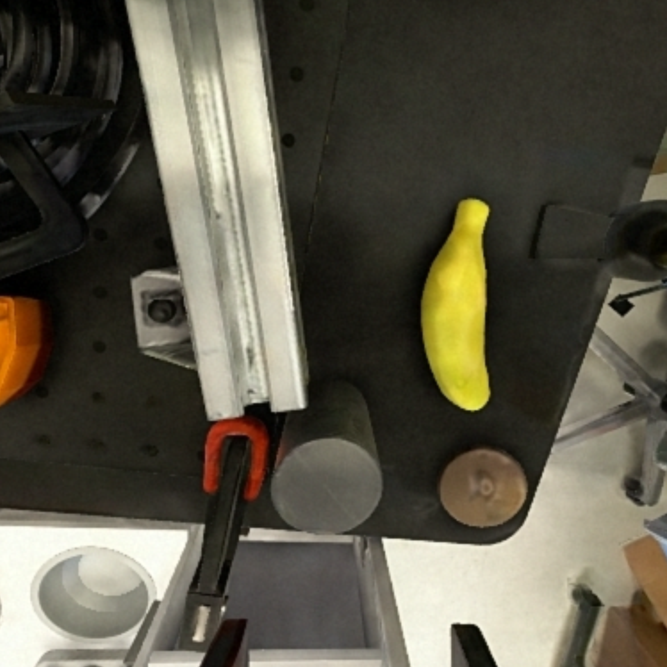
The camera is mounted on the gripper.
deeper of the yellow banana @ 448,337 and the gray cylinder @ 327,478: the yellow banana
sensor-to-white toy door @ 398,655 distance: 16.7 cm
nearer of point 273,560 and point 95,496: point 95,496
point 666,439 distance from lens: 56.8 cm
